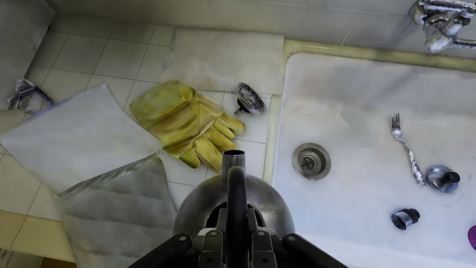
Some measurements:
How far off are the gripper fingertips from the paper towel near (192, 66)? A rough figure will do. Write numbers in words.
Forty-two centimetres
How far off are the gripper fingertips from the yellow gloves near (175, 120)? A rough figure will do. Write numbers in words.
Twenty-eight centimetres
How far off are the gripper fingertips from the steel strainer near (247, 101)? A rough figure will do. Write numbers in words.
Twenty-seven centimetres
